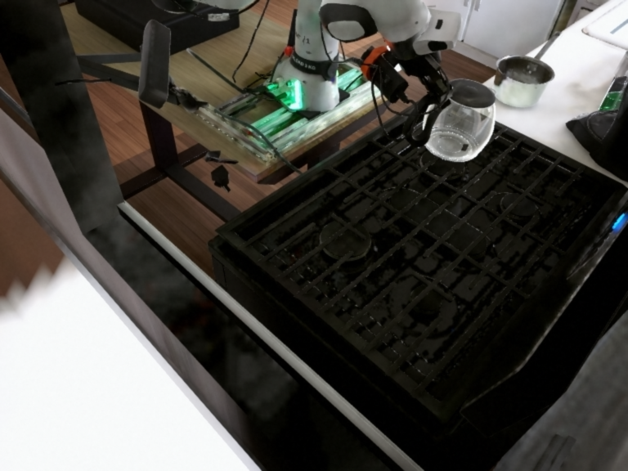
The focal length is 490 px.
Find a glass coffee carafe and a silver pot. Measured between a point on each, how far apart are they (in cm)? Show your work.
Glass coffee carafe: at (452, 141), depth ≈ 104.9 cm
Silver pot: at (517, 91), depth ≈ 131.0 cm
Offset across the image ≈ 30.6 cm
Depth offset = 131.0 - 104.9 = 26.1 cm
Distance = √(offset across the image² + depth offset²) = √(30.6² + 26.1²) = 40.2 cm
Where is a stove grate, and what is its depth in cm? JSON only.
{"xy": [587, 234], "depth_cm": 99.6}
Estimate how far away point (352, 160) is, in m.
1.165
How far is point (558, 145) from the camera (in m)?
1.245
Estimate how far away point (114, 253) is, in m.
0.949
